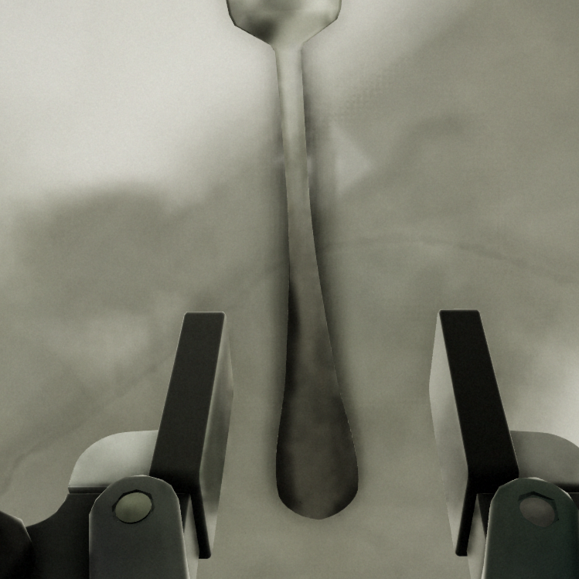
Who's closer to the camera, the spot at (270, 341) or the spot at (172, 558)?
The spot at (172, 558).
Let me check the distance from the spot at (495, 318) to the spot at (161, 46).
10.2 centimetres.
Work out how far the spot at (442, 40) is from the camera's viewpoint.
16.9 centimetres.
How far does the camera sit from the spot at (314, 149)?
17.9 centimetres.
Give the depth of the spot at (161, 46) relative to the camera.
17.3 centimetres.
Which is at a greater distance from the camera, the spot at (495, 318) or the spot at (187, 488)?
The spot at (495, 318).
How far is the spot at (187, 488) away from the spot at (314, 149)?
9.3 centimetres.
